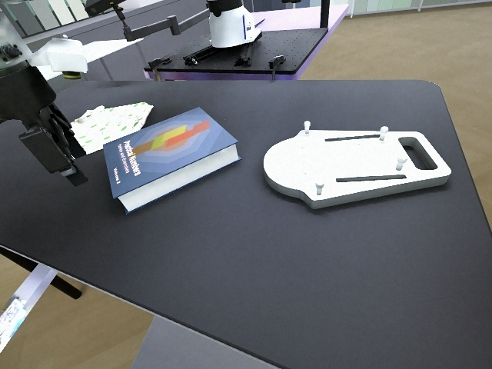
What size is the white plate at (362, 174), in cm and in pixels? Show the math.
Physical span: about 28.3 cm
Edges: (264, 174), (429, 142)
Span in pixels = sqrt((429 - 264)^2 + (174 - 142)^2) = 168 px
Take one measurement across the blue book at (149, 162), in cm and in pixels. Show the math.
Physical span: about 23.4 cm
Edges: (110, 182), (222, 127)
Span in pixels = sqrt((222 - 110)^2 + (182 - 127)^2) = 125 px
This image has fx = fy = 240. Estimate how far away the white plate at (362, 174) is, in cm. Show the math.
Depth = focal length * physical span / span in pixels = 240 * 28.3 / 168 = 40.4 cm
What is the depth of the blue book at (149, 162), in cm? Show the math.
Depth = focal length * physical span / span in pixels = 240 * 23.4 / 125 = 44.9 cm
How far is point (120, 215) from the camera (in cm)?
42.1
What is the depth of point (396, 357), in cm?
22.8
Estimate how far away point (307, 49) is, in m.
0.848
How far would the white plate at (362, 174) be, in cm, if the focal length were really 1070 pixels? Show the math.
Depth = focal length * physical span / span in pixels = 1070 * 28.3 / 168 = 180.2 cm
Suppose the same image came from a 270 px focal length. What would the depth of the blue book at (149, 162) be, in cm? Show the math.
Depth = focal length * physical span / span in pixels = 270 * 23.4 / 125 = 50.5 cm
